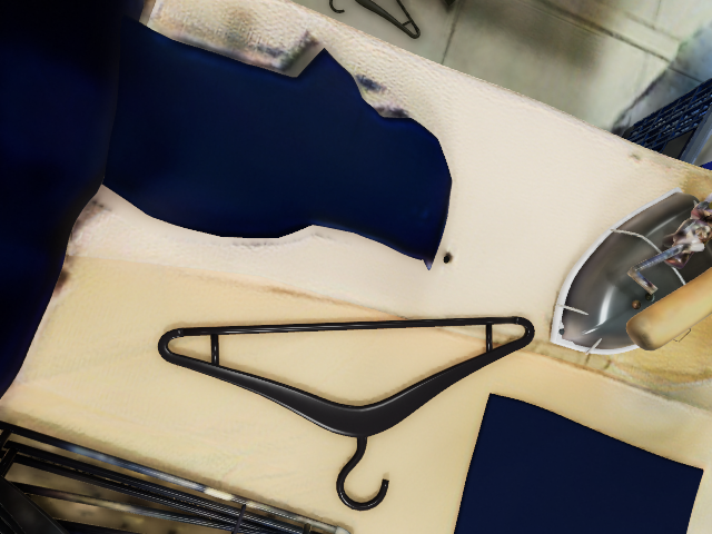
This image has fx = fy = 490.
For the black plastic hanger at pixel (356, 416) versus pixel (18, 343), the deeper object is the black plastic hanger at pixel (356, 416).
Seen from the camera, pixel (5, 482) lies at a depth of 0.394 m.
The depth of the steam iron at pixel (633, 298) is 0.486 m.
